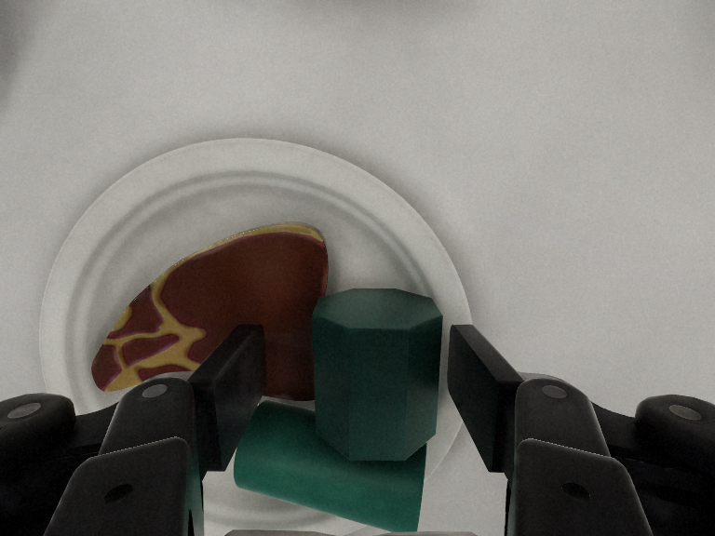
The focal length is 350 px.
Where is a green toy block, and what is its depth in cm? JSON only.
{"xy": [372, 349], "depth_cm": 9.2}
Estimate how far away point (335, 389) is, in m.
0.100
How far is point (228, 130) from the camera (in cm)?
12.5
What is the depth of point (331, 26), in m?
0.119
